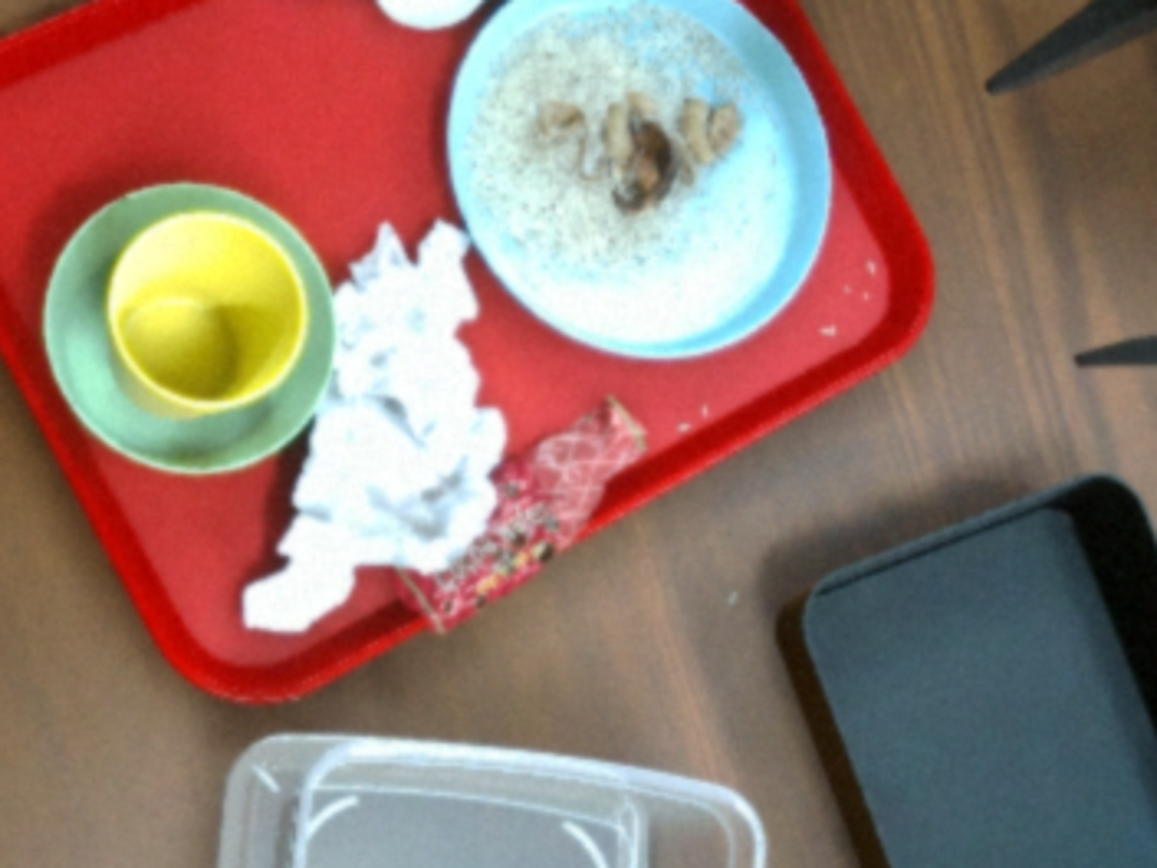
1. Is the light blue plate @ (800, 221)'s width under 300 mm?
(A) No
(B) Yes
(B) Yes
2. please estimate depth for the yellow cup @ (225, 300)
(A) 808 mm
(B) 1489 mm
(A) 808 mm
